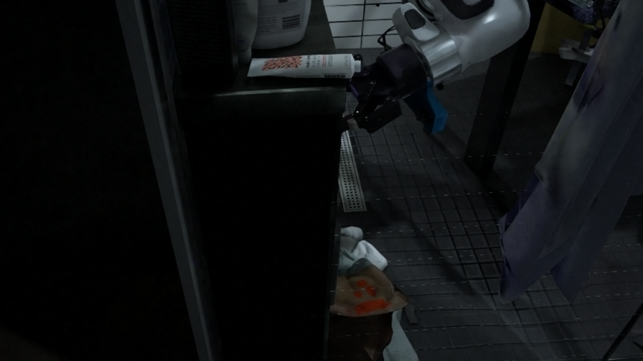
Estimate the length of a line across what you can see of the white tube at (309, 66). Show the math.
True span: about 13.6 cm
Opposite edges: (249, 66), (360, 66)
Span in the image = 360 - 249 = 111 px
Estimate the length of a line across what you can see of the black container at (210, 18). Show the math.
True span: about 7.3 cm
Opposite edges: (167, 16), (232, 10)
Span in the image = sqrt((232 - 167)^2 + (16 - 10)^2) = 65 px
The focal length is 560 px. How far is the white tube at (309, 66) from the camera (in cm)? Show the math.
Depth = focal length * true span / span in the image = 560 * 13.6 / 111 = 68.6 cm
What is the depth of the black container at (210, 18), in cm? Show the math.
Depth = focal length * true span / span in the image = 560 * 7.3 / 65 = 62.9 cm
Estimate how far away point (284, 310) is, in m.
0.990
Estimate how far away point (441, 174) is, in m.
1.866
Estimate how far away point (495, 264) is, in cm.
159.5
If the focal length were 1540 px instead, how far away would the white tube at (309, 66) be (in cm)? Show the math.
Depth = focal length * true span / span in the image = 1540 * 13.6 / 111 = 188.7 cm
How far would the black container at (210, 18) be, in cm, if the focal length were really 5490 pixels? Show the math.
Depth = focal length * true span / span in the image = 5490 * 7.3 / 65 = 616.6 cm
